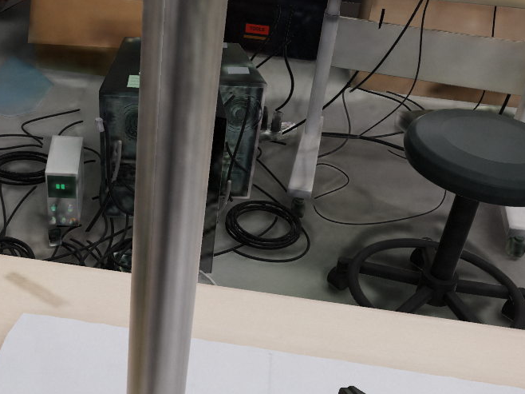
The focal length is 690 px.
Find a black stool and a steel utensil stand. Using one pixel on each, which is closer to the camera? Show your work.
Black stool: pixel (483, 141), depth ≈ 127.6 cm
Steel utensil stand: pixel (166, 211), depth ≈ 17.3 cm
Depths: 17.3 < 127.6
Closer: steel utensil stand
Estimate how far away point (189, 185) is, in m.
0.170
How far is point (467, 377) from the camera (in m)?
0.525
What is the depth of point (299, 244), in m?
1.751
